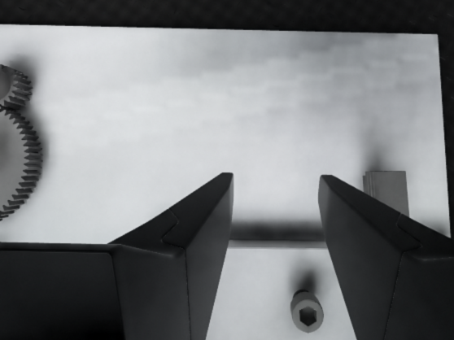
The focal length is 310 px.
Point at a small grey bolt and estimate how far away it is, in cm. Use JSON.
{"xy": [307, 304], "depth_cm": 12.4}
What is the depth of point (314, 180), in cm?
15.8
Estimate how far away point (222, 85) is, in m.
0.164
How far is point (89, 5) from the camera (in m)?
0.177
